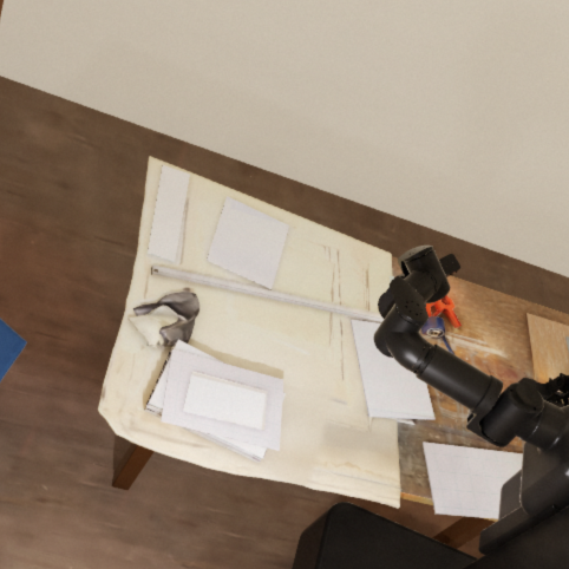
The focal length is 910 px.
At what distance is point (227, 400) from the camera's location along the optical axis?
217.8cm

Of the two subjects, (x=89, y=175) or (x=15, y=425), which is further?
(x=89, y=175)

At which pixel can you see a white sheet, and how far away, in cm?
(255, 241), 257.4 cm

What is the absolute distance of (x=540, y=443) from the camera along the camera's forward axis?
1.936 metres

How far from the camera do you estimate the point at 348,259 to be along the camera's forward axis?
8.827ft

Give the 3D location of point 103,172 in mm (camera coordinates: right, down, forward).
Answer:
(-691, -425, 3478)

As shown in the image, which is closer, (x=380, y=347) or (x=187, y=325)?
(x=380, y=347)

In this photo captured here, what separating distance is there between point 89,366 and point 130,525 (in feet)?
1.822

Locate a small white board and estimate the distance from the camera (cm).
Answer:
(207, 399), 215.7 cm

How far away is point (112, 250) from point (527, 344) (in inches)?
58.55

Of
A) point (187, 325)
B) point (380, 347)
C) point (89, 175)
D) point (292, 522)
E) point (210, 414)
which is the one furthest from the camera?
point (89, 175)

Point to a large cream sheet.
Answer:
[326,404]

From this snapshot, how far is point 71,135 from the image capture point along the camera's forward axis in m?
3.522

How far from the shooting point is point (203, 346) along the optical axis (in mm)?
2306

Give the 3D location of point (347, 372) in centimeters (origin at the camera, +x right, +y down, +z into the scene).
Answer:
(17.1, 23.8, 244.6)

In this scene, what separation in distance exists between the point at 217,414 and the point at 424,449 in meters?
0.598

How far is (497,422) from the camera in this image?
193.7 cm

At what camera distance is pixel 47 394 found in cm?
285.5

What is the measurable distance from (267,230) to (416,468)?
0.790 meters

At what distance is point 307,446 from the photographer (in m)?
2.259
